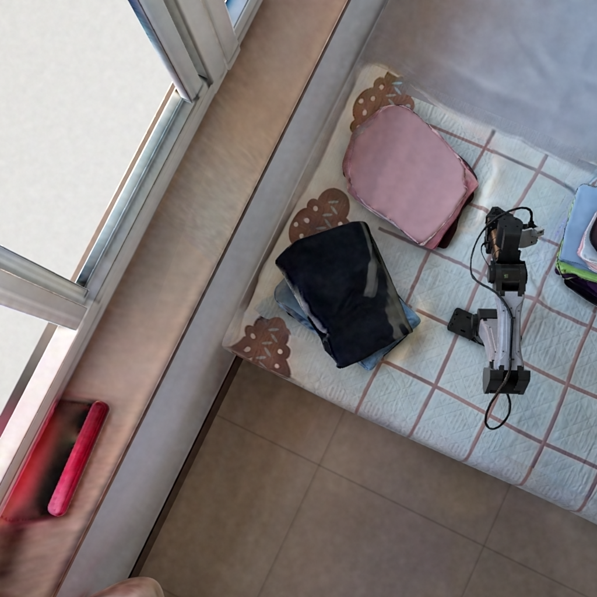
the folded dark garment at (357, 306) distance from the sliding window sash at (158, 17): 0.94 m
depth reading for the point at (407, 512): 2.65 m
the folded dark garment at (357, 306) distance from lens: 2.13 m
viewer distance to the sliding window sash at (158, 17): 1.49 m
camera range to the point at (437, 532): 2.63 m
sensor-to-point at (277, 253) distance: 2.32 m
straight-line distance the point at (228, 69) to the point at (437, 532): 1.63 m
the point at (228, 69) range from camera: 1.92 m
